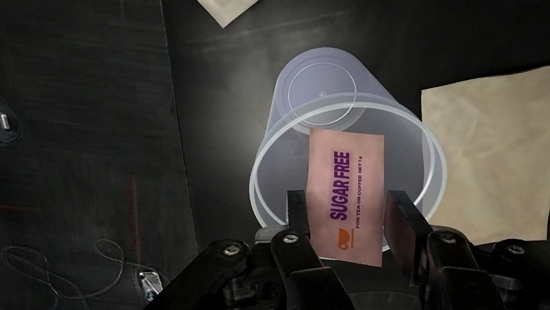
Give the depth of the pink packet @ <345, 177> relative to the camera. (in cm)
18.0 centimetres
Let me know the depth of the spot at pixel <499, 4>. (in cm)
24.7 centimetres
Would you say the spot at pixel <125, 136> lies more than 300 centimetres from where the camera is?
nope
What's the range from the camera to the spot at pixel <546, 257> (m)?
0.114 metres
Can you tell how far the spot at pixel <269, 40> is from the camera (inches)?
10.2 inches
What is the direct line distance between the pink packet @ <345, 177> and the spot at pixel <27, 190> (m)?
1.755 metres
